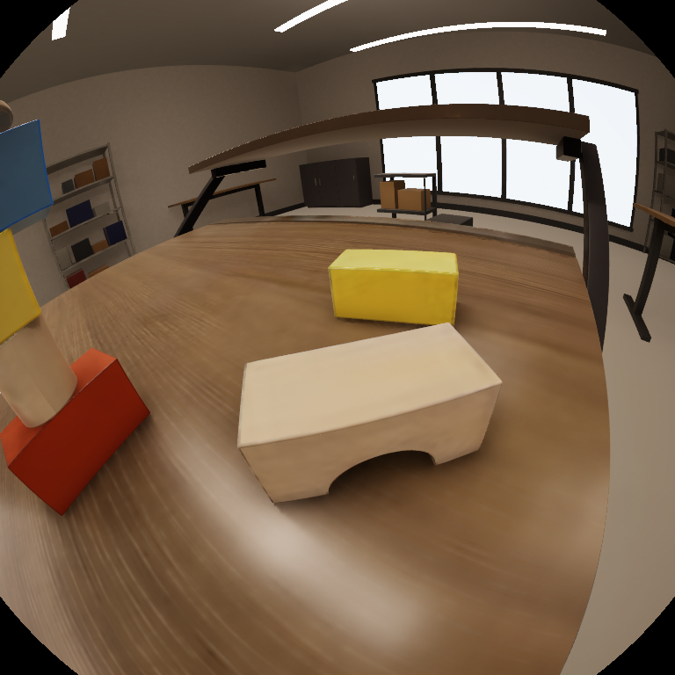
Report the depth value at the point at (159, 418).

About 10.1 centimeters.

What distance is the red block at (43, 449) from the camera at?

Roughly 5.7 centimeters from the viewpoint.

For this photo, is the long yellow block at (386, 293) or the natural wood cylinder at (36, 396) closer to the camera?

The natural wood cylinder is nearer the lens.

Measure how far the natural wood arch block at (290, 431) and the natural wood cylinder at (36, 396) are from each other.

About 8.5 centimeters.

From this vantage point, how far off is the point at (515, 438)?

About 7.7 centimeters from the camera.

distance from camera to the point at (184, 274)?

About 26.0 centimeters from the camera.

